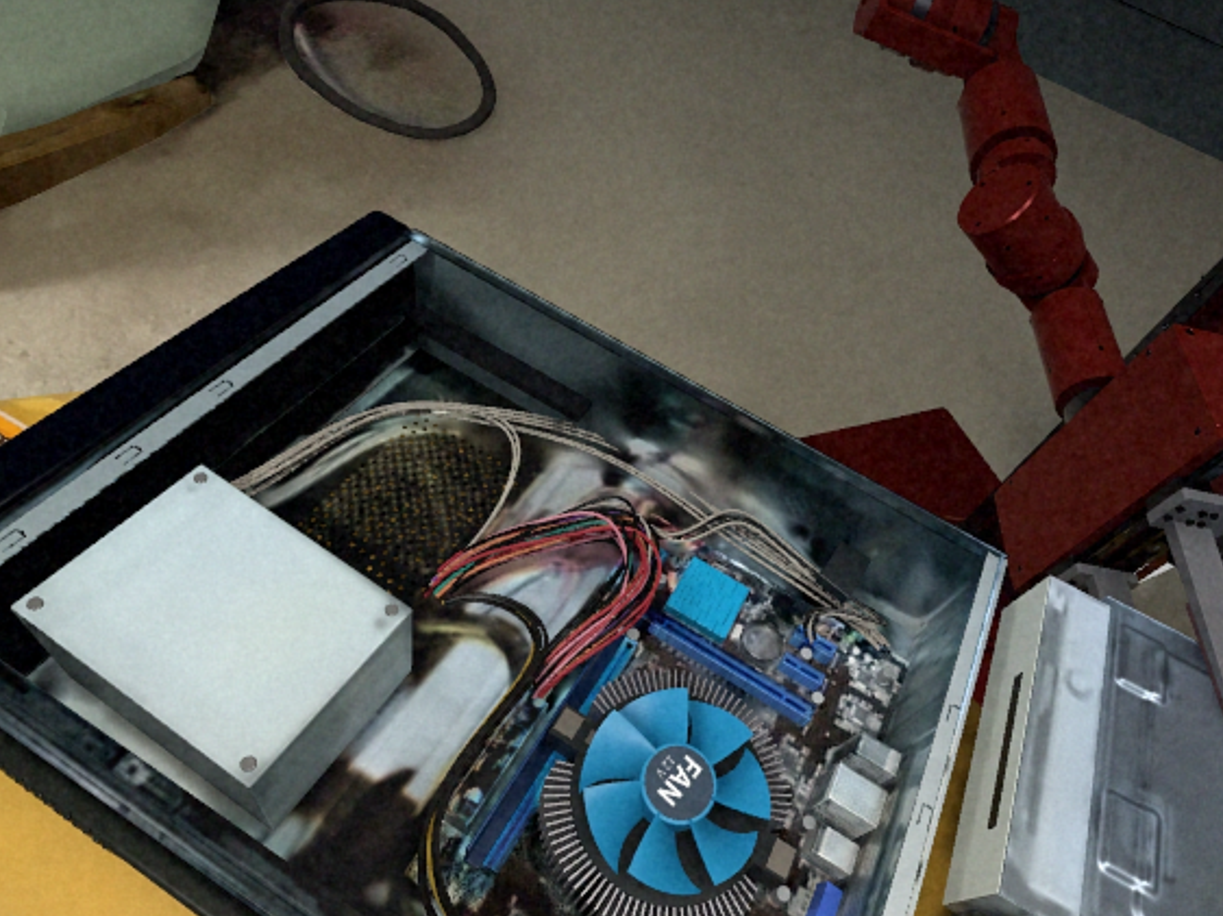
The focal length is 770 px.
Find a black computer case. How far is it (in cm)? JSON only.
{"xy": [146, 679], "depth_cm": 28.0}
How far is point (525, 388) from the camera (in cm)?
43.4
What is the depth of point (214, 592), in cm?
30.4
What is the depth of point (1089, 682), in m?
0.329
